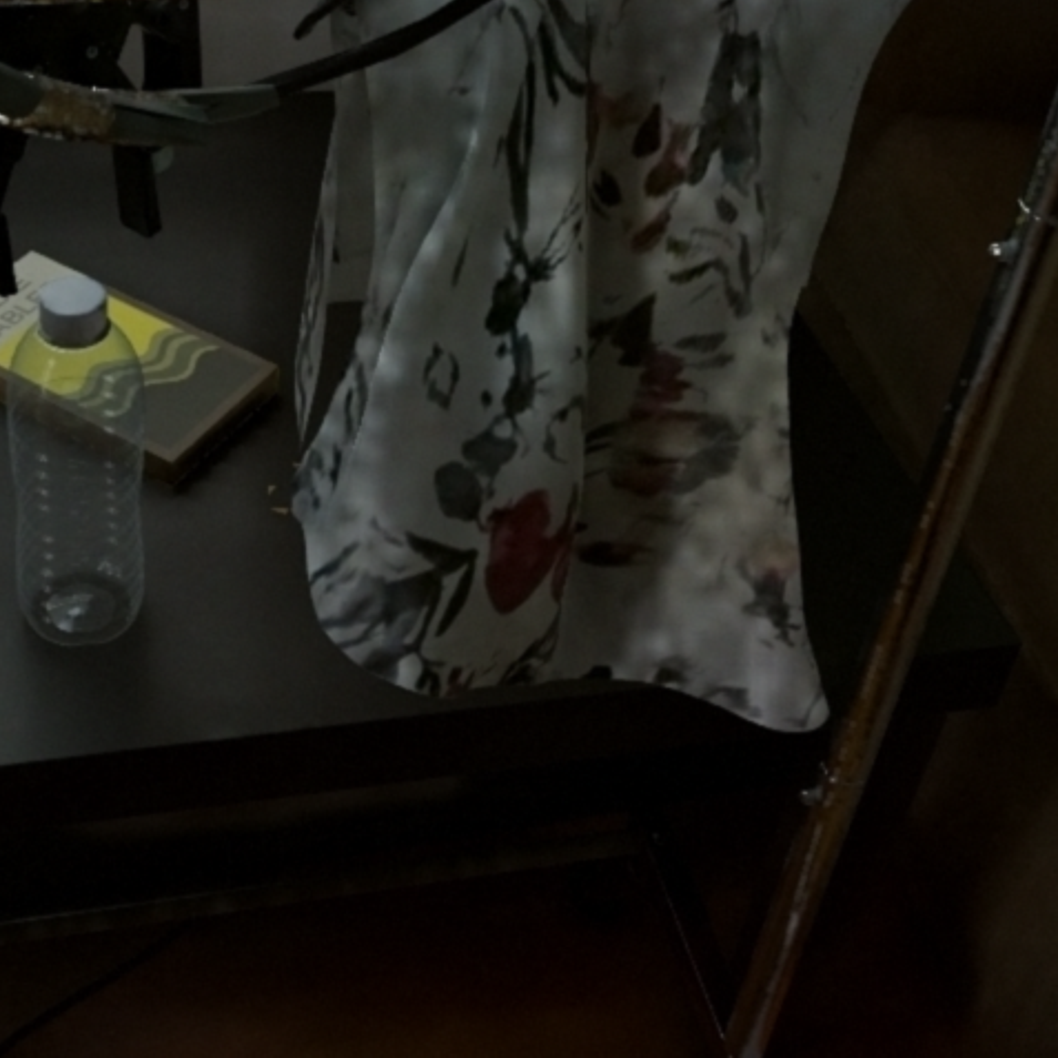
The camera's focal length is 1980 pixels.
| the water bottle near (x=56, y=446) measured width | 5.8 centimetres. |
| the water bottle near (x=56, y=446) camera range | 87.0 centimetres. |
